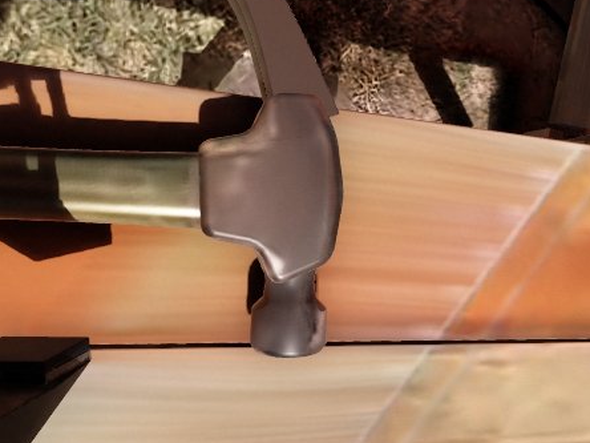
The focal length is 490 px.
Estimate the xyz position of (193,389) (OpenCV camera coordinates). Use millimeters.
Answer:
(-39, 66, 197)

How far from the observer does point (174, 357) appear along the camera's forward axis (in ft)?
0.641

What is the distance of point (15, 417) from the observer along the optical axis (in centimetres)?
11.4

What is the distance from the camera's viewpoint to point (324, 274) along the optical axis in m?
0.204

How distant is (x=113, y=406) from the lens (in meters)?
0.192

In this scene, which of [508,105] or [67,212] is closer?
[67,212]

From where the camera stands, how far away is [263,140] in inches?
6.69

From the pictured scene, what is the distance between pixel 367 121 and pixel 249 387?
0.119 meters

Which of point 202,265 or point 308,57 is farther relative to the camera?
point 202,265

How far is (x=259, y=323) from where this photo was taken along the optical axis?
177 millimetres

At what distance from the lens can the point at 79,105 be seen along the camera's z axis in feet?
0.606

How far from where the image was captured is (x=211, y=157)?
6.58 inches

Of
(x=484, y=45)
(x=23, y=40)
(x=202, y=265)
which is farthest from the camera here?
(x=484, y=45)

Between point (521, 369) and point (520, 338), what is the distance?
0.016 meters

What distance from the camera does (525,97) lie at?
0.953 meters

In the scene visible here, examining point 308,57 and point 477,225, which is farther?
point 477,225

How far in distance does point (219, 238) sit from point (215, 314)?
0.041m

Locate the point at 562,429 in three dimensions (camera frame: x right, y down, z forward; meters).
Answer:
(0.137, 0.106, 0.231)

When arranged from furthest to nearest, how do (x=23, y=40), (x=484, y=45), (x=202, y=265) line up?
(x=484, y=45) → (x=23, y=40) → (x=202, y=265)

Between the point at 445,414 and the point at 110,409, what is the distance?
143 mm

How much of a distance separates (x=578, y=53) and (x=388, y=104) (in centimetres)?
38.6

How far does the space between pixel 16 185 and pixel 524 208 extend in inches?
7.76

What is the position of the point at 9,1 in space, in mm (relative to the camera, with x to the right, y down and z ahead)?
(-406, -314, 801)
